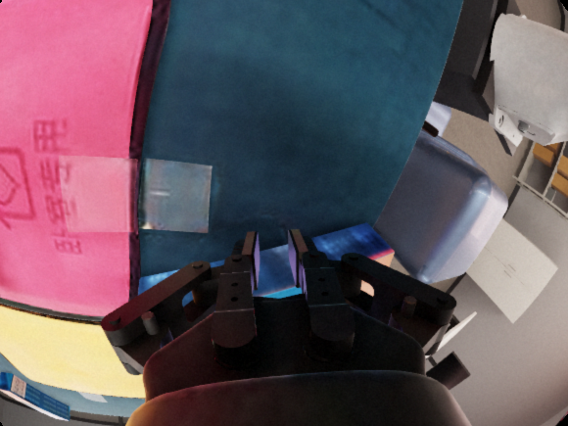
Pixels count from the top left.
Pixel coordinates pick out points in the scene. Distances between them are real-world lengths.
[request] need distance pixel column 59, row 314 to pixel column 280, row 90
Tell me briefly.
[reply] Approximately 285 mm.
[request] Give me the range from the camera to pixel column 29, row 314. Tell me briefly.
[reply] Roughly 137 mm from the viewpoint.
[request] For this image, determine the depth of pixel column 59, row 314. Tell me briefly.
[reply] That's 152 mm.
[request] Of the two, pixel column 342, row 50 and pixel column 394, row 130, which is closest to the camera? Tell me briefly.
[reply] Pixel column 342, row 50 is in front.
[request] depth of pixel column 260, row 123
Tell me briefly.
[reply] Depth: 138 mm.
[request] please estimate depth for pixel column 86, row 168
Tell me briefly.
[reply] Close to 108 mm.
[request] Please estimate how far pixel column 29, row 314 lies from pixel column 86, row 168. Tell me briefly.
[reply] They're about 209 mm apart.
